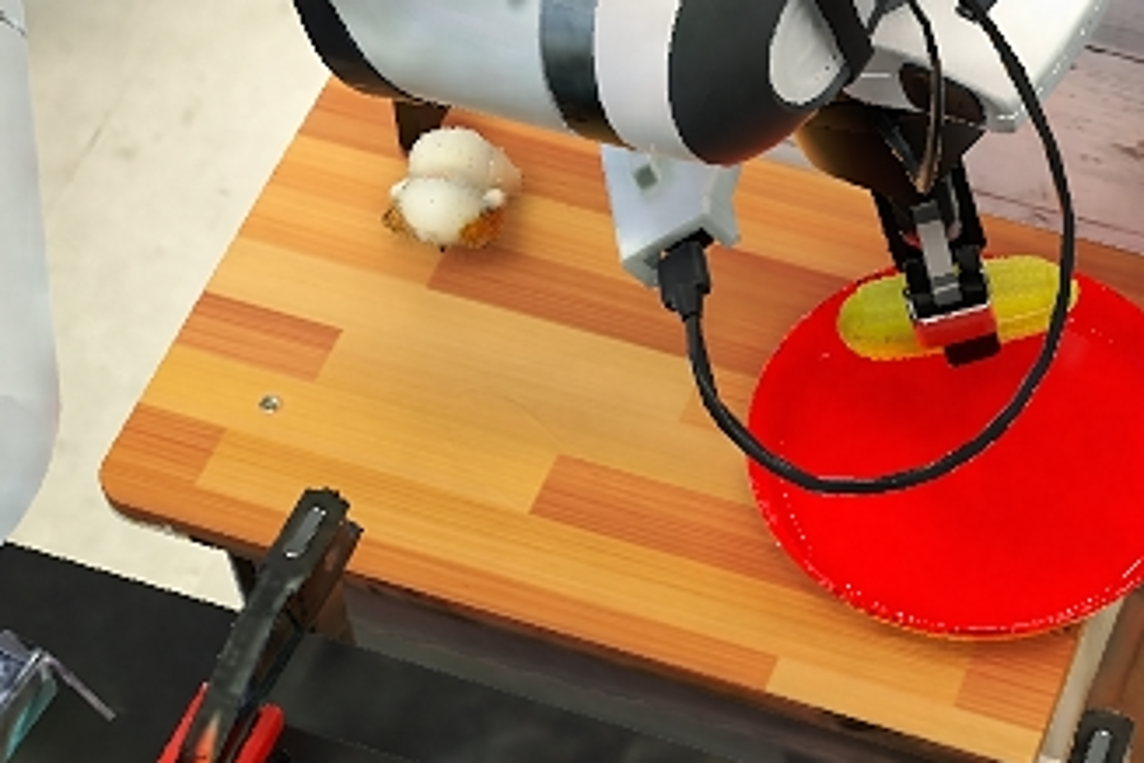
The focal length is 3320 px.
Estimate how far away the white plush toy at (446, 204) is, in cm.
145.4
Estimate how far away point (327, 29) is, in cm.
104.7
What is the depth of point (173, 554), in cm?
199.0
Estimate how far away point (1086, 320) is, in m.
1.359
